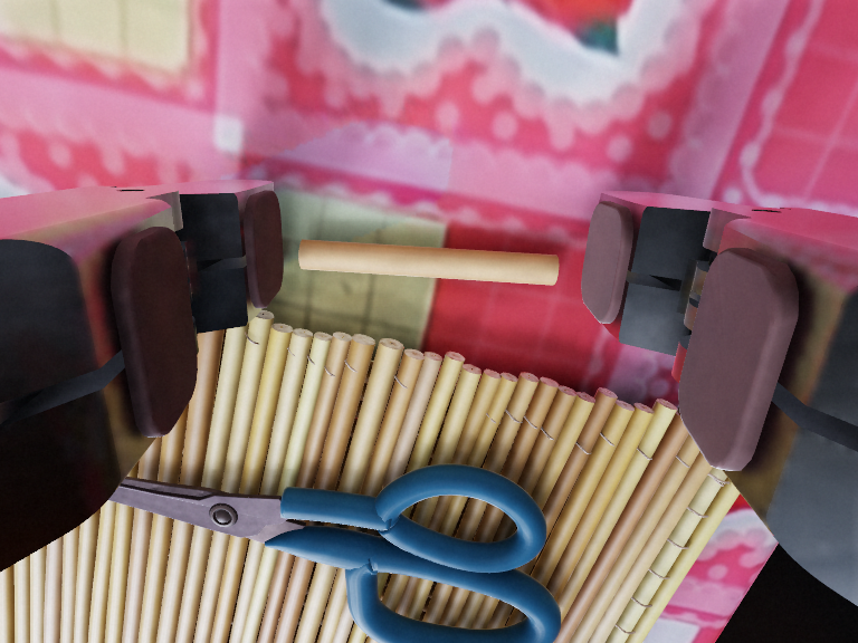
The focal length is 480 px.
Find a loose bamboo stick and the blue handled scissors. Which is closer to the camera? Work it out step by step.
Loose bamboo stick: pixel (363, 252), depth ≈ 15.3 cm
Blue handled scissors: pixel (393, 548), depth ≈ 17.4 cm
Compare the depths: 15.3 < 17.4
Closer to the camera: loose bamboo stick
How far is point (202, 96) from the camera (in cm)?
14.9
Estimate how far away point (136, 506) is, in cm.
17.7
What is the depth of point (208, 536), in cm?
19.2
